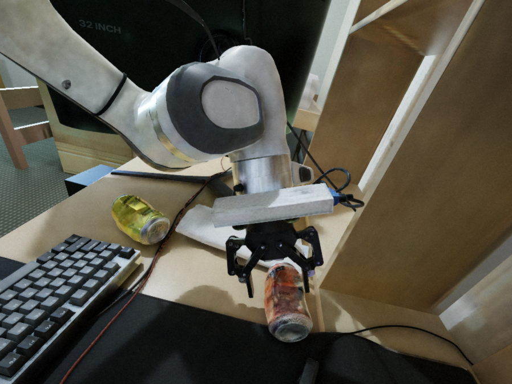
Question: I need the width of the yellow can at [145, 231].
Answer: About 76 millimeters.

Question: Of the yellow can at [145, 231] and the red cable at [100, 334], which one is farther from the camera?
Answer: Farther: the yellow can

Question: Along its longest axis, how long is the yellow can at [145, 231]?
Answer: Somewhere around 123 millimeters.

